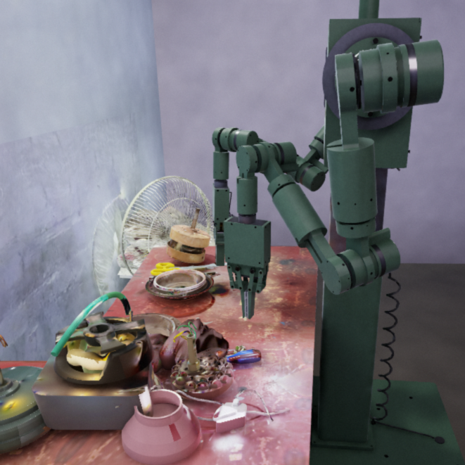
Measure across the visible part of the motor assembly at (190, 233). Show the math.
Actual size ≈ 18.6 cm
Edge pixels: (183, 262), (197, 207)
Apparent size = √((197 - 183)² + (262 - 207)²) = 57 px
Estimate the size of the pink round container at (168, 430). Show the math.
Actual size ≈ 11.9 cm
Edge pixels: (134, 406), (185, 457)
Apparent size = √((185 - 134)² + (457 - 406)²) = 72 px
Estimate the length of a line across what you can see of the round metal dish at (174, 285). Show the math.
Actual size ≈ 19.5 cm
Edge pixels: (145, 285), (213, 285)
Apparent size = 213 - 145 = 68 px
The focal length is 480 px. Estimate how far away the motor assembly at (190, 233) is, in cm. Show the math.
Depth = focal length × actual size / apparent size = 480 × 18.6 / 57 = 156.6 cm
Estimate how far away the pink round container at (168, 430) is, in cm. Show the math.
Depth = focal length × actual size / apparent size = 480 × 11.9 / 72 = 79.3 cm
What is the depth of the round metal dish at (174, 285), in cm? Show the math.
Depth = focal length × actual size / apparent size = 480 × 19.5 / 68 = 137.6 cm
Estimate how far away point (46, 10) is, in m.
1.688
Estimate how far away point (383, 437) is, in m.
1.430
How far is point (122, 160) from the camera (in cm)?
250.5
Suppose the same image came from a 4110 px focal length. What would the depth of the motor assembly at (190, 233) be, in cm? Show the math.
Depth = focal length × actual size / apparent size = 4110 × 18.6 / 57 = 1341.2 cm
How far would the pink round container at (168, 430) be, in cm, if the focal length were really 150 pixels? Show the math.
Depth = focal length × actual size / apparent size = 150 × 11.9 / 72 = 24.8 cm
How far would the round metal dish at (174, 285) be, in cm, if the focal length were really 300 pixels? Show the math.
Depth = focal length × actual size / apparent size = 300 × 19.5 / 68 = 86.0 cm
